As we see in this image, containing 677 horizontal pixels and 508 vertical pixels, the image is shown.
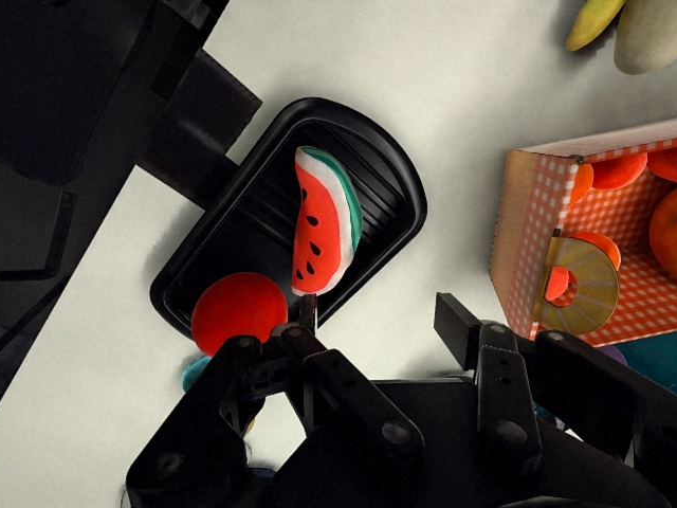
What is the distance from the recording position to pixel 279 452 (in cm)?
45.9

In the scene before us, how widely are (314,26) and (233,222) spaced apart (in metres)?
0.162

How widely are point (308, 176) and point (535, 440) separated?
19.5 centimetres

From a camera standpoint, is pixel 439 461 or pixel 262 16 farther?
pixel 262 16

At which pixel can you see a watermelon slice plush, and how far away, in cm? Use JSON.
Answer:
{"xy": [319, 219], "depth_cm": 23.4}

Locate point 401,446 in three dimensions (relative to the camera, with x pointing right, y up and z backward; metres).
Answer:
(0.013, -0.040, -0.065)

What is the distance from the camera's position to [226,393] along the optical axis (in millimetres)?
86

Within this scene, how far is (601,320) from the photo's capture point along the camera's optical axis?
0.695ft

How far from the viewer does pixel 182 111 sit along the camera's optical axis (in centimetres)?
22.2

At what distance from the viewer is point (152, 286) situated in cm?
25.7

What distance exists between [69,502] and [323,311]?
513 mm

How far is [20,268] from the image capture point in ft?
3.301

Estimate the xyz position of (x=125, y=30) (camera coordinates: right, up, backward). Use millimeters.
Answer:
(-163, 171, -226)

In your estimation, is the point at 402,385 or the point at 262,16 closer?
the point at 402,385

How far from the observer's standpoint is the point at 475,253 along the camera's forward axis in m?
0.335

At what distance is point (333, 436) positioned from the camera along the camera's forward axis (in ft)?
0.245

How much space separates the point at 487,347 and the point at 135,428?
0.460 m

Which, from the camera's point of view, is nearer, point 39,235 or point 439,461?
point 439,461
